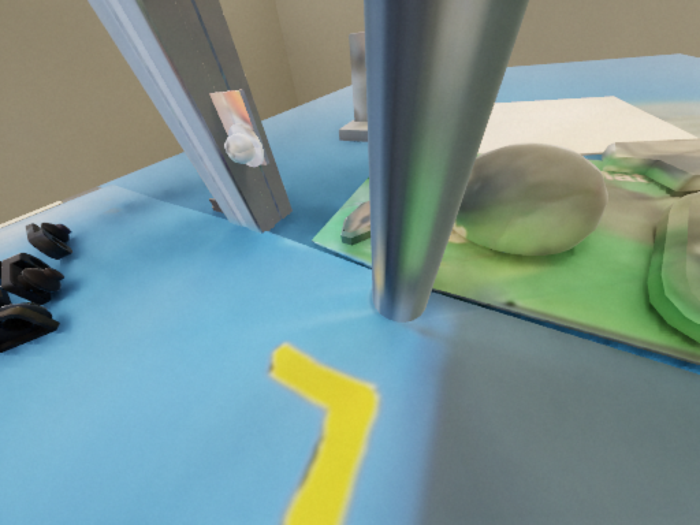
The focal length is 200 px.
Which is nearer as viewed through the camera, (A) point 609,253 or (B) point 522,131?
(A) point 609,253

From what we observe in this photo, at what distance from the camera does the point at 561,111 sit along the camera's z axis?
28.7 centimetres

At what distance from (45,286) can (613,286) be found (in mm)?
317

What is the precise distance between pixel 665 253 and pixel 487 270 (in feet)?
0.250

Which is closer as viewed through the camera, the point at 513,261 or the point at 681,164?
the point at 513,261

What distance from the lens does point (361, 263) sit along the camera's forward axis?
126 millimetres

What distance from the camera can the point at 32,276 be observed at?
122mm

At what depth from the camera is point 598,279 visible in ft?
0.332

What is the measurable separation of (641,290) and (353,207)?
0.536 feet

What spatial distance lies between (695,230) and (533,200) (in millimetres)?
83

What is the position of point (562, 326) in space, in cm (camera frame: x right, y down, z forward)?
(9.3, 2.8, 8.9)

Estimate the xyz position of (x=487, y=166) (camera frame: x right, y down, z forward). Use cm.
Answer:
(7.7, -5.4, 11.4)

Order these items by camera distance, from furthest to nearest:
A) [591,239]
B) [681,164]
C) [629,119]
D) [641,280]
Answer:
[629,119] > [681,164] > [591,239] > [641,280]

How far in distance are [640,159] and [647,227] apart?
0.078 m

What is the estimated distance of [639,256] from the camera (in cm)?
10.8

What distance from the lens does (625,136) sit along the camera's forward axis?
0.213 metres

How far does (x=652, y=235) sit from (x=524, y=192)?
93 mm

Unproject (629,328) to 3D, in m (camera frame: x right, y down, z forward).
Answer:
(0.116, 0.028, 0.084)

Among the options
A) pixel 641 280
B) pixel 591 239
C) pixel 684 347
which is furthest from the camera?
pixel 591 239

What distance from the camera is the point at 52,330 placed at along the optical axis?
11.3 centimetres

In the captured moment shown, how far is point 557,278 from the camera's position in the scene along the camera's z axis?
0.104 m

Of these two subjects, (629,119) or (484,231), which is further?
(629,119)

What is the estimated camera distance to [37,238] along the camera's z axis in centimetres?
14.8
